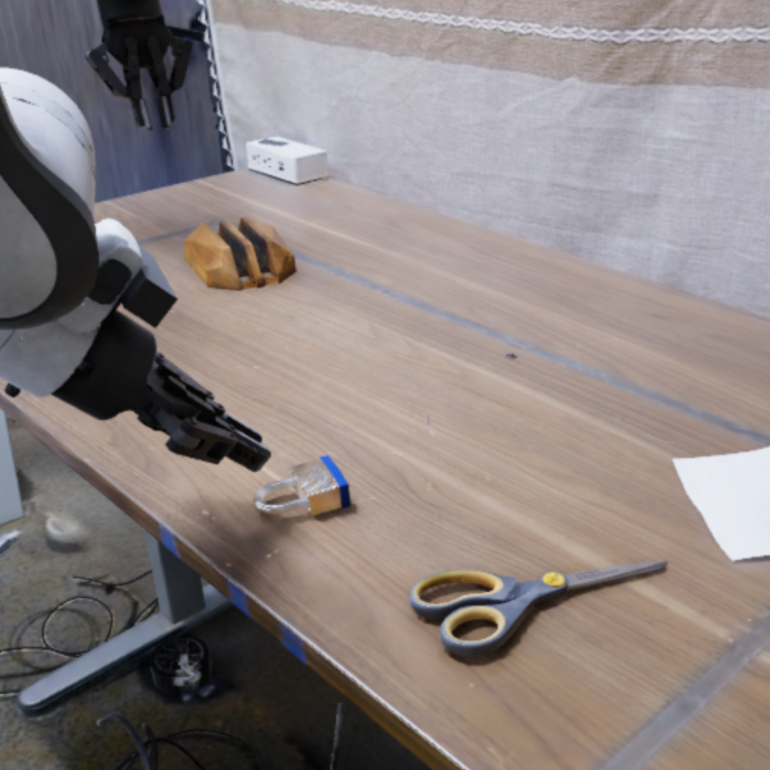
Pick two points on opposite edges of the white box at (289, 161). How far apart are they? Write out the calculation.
Physical size ≈ 15.4 cm
Edges: (246, 149), (328, 172)
Size in pixels = √((328 - 246)² + (172 - 149)²) = 85 px
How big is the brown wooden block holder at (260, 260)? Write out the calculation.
Physical size ≈ 14.0 cm
Edges: (187, 262), (288, 246)
Size in pixels = √((288 - 187)² + (262 - 246)²) = 102 px
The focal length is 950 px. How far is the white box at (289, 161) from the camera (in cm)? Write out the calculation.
Depth = focal length · physical size / size in pixels = 950 · 15.4 / 85 = 172.1 cm
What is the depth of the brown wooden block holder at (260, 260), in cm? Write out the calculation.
Depth = focal length · physical size / size in pixels = 950 · 14.0 / 102 = 130.4 cm
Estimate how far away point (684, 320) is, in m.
1.128
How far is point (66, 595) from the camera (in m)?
2.056
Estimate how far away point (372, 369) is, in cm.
102.8
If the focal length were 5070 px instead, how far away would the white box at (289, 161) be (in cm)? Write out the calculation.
Depth = focal length · physical size / size in pixels = 5070 · 15.4 / 85 = 918.6 cm
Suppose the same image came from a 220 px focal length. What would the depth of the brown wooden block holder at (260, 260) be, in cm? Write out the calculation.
Depth = focal length · physical size / size in pixels = 220 · 14.0 / 102 = 30.2 cm
